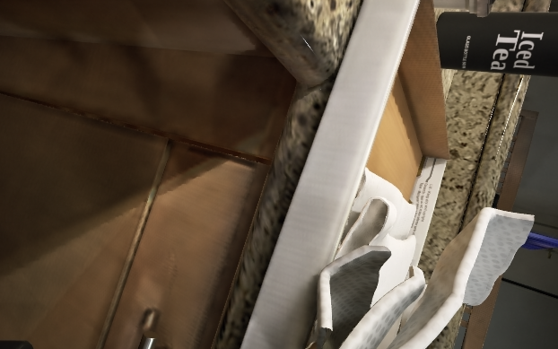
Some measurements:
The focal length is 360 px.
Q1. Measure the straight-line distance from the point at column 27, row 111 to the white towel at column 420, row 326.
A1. About 543 millimetres.

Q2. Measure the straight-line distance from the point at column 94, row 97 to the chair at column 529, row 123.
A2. About 1646 millimetres.

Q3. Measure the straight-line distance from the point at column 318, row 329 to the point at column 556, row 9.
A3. About 1164 millimetres.

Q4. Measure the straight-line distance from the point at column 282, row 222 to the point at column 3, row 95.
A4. About 522 millimetres.

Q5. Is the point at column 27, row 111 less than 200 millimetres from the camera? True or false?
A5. False.

